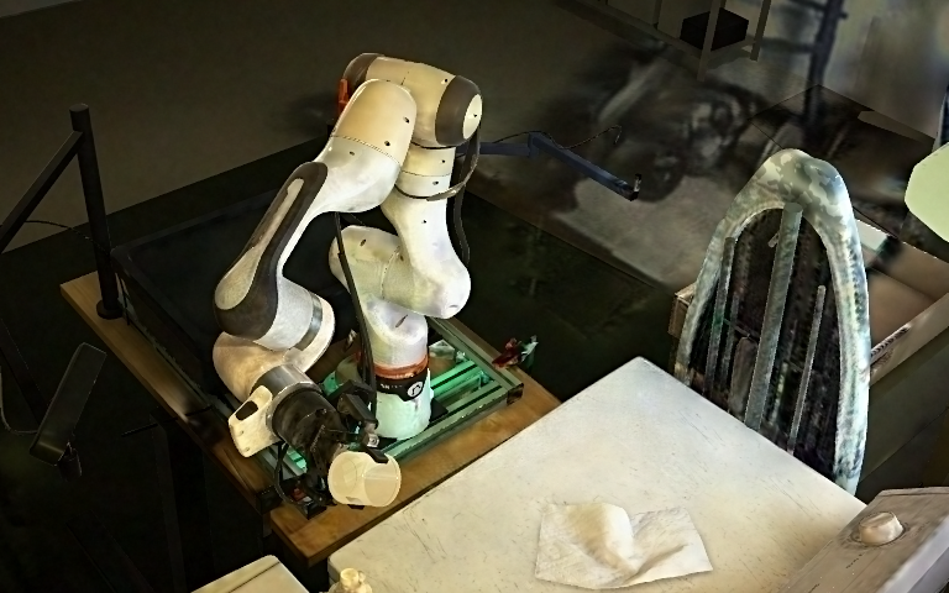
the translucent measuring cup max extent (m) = 0.1
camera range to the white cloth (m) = 1.7
